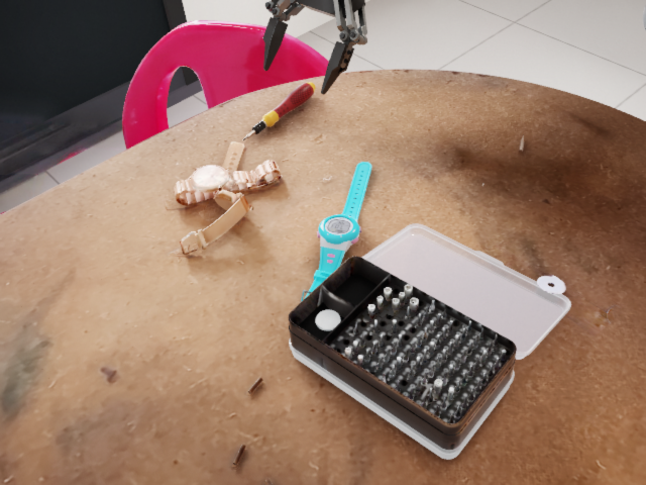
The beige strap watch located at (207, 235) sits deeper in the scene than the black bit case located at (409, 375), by 0.15 m.
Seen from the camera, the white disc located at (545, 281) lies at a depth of 0.63 m.
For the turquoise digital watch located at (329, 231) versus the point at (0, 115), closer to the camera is the turquoise digital watch located at (329, 231).
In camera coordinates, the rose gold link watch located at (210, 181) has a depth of 0.73 m.
